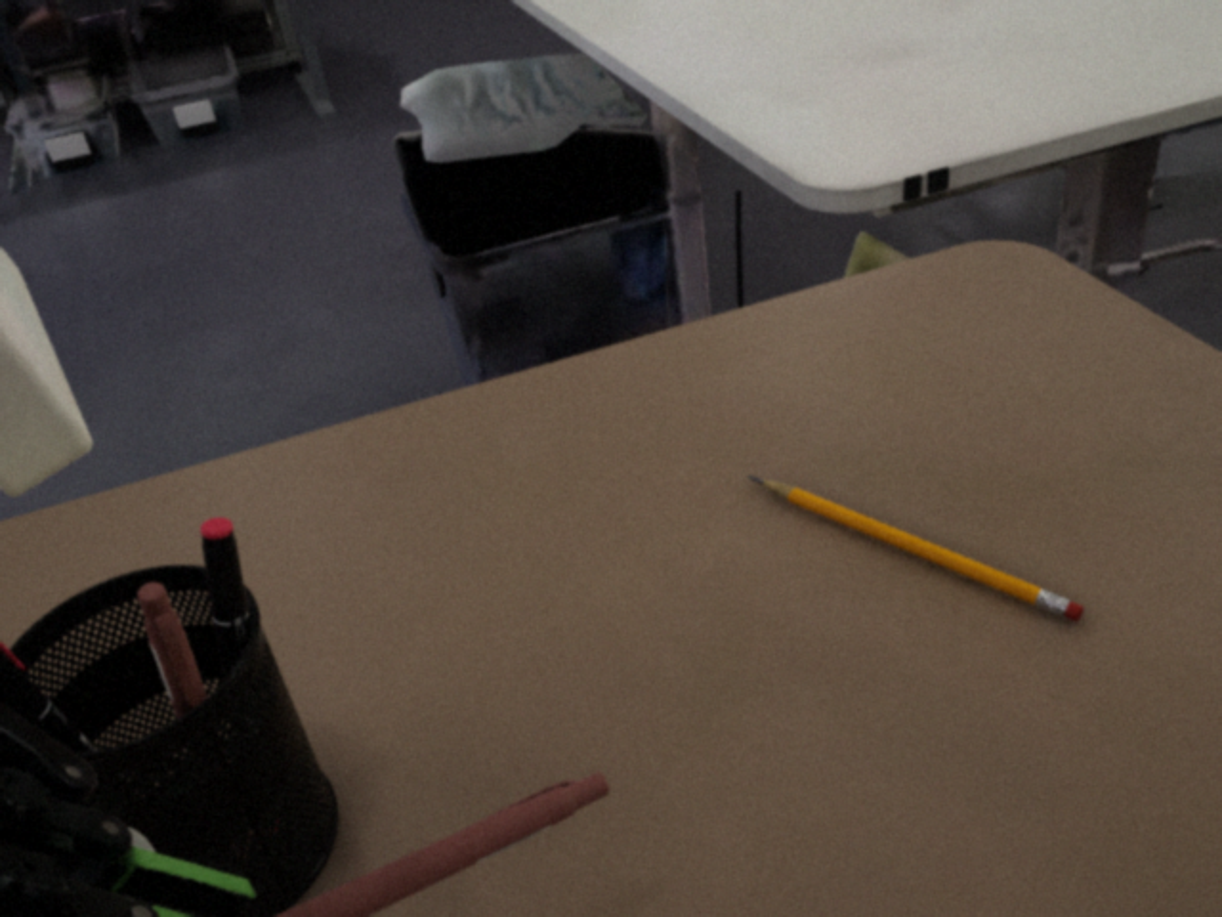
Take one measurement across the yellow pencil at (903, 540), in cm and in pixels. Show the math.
Real span ≈ 16.0 cm
Edges: (748, 476), (1081, 615)
Span in the image = sqrt((1081 - 748)^2 + (615 - 476)^2) = 361 px
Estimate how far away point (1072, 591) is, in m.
0.466
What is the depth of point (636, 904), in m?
0.376
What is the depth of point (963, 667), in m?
0.441
